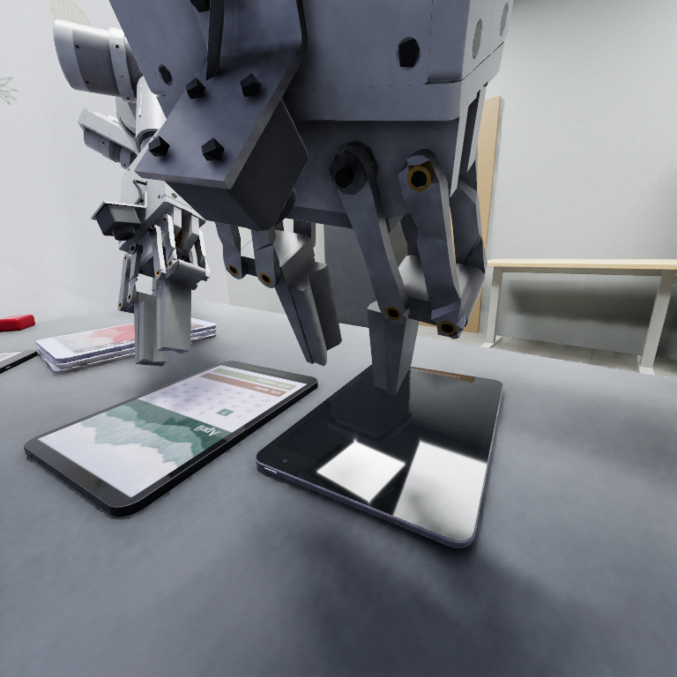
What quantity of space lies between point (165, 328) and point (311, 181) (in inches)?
8.28

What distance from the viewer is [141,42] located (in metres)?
0.085

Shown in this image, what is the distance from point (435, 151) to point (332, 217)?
0.038 metres

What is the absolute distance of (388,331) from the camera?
0.431 feet

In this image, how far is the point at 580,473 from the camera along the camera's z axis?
19.2 cm

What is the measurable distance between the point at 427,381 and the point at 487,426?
85mm

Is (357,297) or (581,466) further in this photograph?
(357,297)

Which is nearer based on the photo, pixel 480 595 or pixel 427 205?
pixel 427 205

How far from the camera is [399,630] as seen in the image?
0.382 feet

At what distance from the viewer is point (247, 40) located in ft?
0.227

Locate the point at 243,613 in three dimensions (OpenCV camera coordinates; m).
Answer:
(-0.036, 0.105, 0.124)

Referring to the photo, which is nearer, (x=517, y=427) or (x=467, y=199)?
(x=467, y=199)

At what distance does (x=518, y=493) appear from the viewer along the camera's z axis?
0.179 meters

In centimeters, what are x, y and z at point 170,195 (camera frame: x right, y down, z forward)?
(-14.7, -12.5, 28.2)

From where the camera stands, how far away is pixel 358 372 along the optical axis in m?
0.355

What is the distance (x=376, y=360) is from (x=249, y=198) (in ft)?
0.331

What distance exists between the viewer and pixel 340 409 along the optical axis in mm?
262
